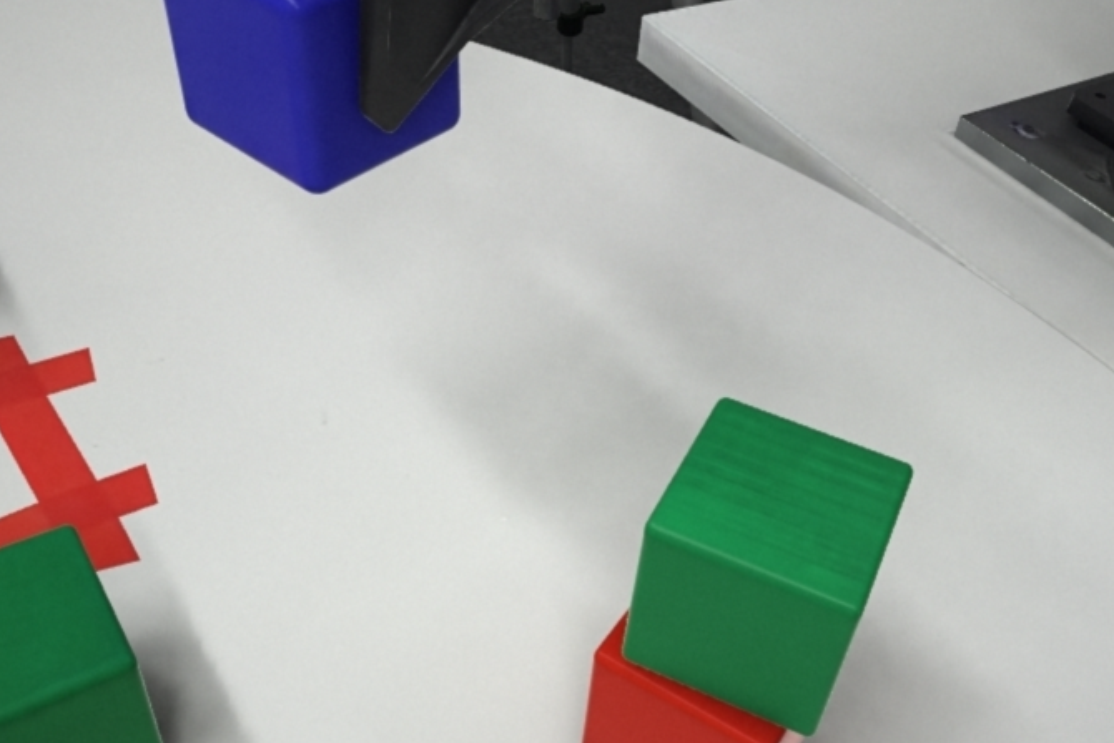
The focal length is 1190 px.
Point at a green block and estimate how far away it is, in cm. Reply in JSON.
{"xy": [773, 572], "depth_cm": 25.0}
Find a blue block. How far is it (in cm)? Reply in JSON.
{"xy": [243, 40], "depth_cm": 25.6}
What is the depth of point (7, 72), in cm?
54.1
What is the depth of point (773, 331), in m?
0.472
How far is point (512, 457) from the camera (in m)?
0.403
